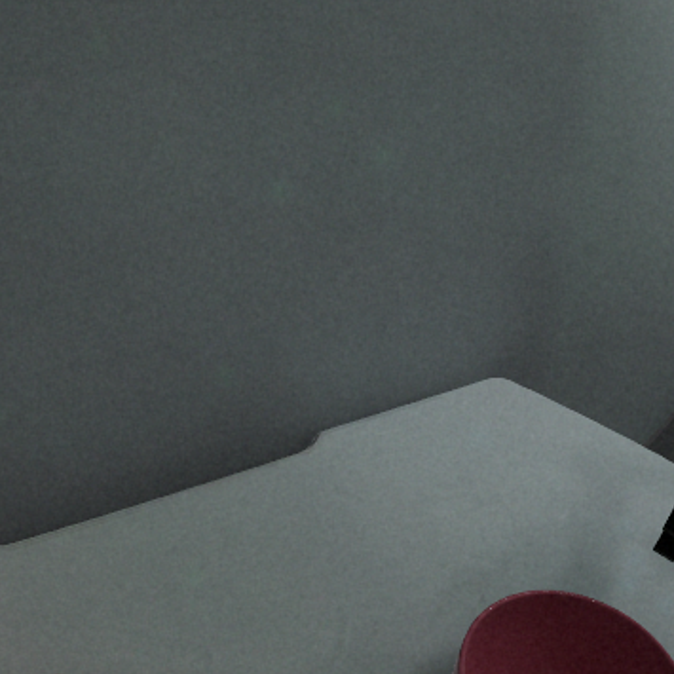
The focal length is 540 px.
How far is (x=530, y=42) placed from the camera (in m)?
0.68

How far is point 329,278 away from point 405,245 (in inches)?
4.63

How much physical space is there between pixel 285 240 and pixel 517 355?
0.56m

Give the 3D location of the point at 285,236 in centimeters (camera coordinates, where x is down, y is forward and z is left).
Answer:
(-9.1, 48.4, 4.4)

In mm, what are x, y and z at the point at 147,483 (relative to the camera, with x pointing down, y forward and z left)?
(131, 453, 171)

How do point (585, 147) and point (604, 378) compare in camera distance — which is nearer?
point (585, 147)

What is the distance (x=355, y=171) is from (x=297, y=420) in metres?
0.26

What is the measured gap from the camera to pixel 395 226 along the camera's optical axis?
58.4 centimetres

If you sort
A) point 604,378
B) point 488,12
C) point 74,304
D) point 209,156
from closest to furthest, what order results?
point 74,304 → point 209,156 → point 488,12 → point 604,378

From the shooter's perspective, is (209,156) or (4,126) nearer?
(4,126)

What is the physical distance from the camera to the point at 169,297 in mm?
418

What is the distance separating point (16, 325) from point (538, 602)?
0.39m

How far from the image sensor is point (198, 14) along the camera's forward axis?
360mm

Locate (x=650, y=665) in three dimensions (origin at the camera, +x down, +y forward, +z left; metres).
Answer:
(0.179, 0.244, -0.199)

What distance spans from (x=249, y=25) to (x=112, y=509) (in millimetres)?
436

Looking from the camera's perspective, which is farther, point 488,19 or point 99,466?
point 488,19

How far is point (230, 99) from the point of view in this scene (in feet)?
1.32

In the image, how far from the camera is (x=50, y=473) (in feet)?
1.25

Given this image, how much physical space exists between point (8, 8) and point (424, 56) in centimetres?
41.6

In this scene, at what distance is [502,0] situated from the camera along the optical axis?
610 millimetres

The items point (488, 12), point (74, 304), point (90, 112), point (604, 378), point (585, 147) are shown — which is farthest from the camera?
point (604, 378)

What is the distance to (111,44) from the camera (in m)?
0.32

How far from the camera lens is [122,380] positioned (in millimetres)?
408
